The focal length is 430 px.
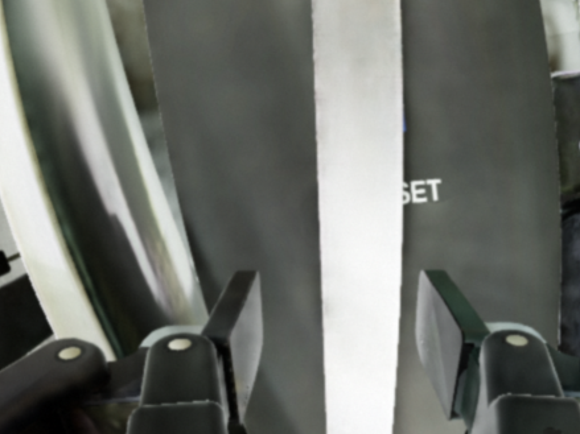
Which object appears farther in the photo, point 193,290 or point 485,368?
point 193,290

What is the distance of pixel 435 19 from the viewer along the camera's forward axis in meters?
0.114

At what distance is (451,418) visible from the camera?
7.8 cm

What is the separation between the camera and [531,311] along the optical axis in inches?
5.31

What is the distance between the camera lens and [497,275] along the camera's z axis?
0.133 meters

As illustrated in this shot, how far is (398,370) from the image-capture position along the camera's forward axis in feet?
0.475

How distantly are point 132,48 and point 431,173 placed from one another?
0.425ft

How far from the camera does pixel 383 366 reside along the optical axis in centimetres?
14.3

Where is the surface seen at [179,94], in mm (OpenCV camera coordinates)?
(-34, -38, 127)

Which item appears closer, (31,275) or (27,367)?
(27,367)

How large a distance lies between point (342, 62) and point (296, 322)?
8.5cm

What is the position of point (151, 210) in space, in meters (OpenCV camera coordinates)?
(-0.053, -0.003, 0.159)

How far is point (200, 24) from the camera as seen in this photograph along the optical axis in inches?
4.77

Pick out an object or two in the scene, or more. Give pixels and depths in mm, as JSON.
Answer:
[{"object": "metal strip", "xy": [373, 195], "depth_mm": 128}, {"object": "black flat case", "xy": [212, 5], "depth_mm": 119}]

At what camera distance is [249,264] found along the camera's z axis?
0.457 ft

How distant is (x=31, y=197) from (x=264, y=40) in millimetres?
79

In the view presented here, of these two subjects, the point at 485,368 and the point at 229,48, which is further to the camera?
the point at 229,48

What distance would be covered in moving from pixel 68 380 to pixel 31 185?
0.065m
